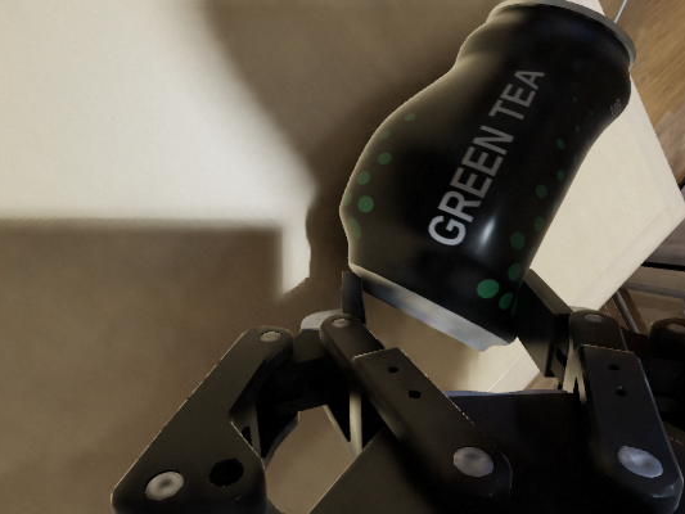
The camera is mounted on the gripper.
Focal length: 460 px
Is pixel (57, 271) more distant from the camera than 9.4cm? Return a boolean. True
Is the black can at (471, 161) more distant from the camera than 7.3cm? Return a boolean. True
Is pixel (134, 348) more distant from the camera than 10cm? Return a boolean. True
